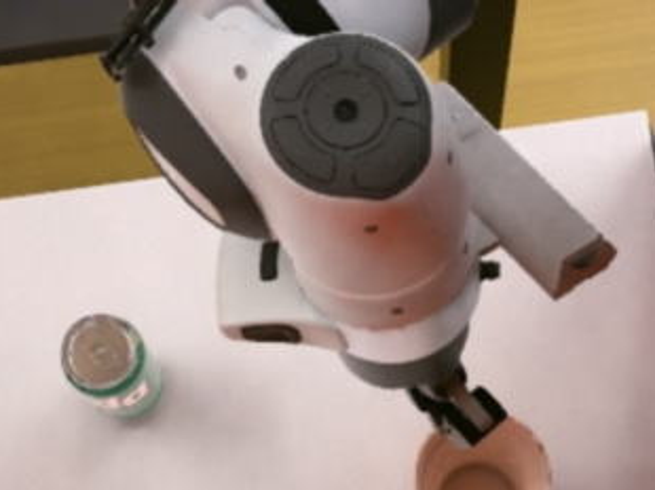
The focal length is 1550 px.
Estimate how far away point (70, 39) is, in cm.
116.5
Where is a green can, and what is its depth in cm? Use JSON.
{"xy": [108, 349], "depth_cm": 101.4}
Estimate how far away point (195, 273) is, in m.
1.127
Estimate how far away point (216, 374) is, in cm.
111.2
